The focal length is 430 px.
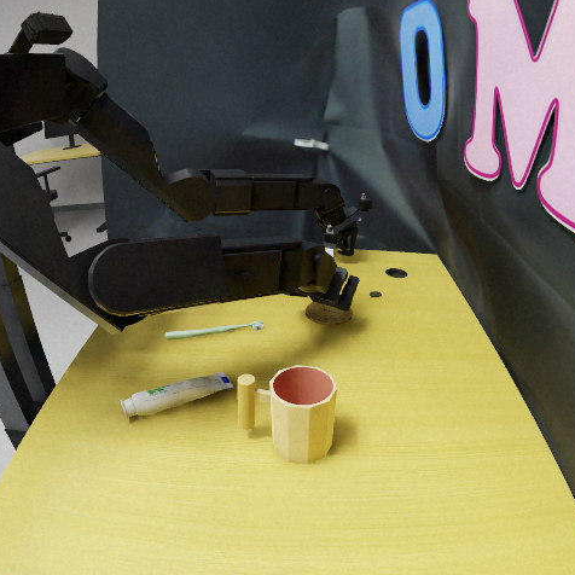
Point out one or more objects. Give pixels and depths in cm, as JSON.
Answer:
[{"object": "white toothpaste tube", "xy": [150, 401], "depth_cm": 60.0}, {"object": "beige cup", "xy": [301, 427], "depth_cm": 49.7}]

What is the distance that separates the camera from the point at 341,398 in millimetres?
648

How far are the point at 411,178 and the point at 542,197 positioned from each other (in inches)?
30.11

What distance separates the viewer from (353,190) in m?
1.425

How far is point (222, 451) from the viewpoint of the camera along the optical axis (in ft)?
1.804

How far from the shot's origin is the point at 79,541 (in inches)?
16.09

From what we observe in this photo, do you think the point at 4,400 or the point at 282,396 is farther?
the point at 4,400

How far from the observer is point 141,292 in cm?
46.4

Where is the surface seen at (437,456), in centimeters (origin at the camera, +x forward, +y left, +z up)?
(53.3, -20.3, -22.8)

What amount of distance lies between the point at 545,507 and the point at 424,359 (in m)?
0.351

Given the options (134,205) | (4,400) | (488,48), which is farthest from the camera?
(134,205)

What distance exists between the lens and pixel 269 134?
1402 millimetres

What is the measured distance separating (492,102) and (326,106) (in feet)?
3.238

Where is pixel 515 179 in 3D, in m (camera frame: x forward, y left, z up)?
(0.488, -0.283, 0.146)

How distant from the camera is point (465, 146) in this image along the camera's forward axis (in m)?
0.621

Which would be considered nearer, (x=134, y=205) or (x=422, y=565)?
(x=422, y=565)

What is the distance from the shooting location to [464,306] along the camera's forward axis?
0.922 metres

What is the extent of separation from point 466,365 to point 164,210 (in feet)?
4.289
